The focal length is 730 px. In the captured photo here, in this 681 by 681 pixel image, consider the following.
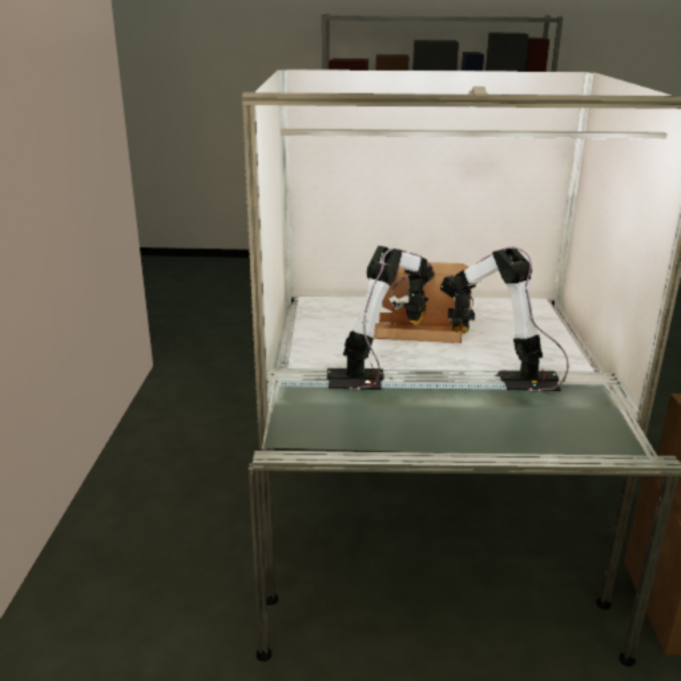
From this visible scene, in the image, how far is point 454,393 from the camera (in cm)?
246.9

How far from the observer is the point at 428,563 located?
2851 mm

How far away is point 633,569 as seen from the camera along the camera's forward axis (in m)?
2.755

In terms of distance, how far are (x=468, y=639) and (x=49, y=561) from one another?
1.619 metres

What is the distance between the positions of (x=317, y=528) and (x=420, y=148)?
1.636 metres

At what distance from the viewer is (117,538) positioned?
2.973m

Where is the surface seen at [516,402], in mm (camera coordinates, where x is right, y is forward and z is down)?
(584, 2414, 205)

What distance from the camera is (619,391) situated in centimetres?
248.2

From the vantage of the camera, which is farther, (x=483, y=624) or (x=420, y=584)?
(x=420, y=584)

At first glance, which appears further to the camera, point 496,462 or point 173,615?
point 173,615

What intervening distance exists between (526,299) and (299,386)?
2.716ft

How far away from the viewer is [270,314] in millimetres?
2687

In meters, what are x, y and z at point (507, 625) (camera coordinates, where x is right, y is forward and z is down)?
(0.588, 2.568, 1.005)

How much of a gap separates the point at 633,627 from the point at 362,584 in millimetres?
949

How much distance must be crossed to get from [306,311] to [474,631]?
1.405 metres

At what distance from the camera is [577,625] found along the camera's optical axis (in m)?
2.570

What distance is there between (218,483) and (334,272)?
109.2cm

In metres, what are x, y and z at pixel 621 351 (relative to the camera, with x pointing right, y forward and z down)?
(0.986, 2.555, 0.040)

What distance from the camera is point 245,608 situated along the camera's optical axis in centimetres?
263.4

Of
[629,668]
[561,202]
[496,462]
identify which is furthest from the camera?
[561,202]

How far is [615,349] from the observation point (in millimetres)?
2618

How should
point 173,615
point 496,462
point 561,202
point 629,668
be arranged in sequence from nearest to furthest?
point 496,462 → point 629,668 → point 173,615 → point 561,202

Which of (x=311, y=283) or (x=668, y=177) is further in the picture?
(x=311, y=283)
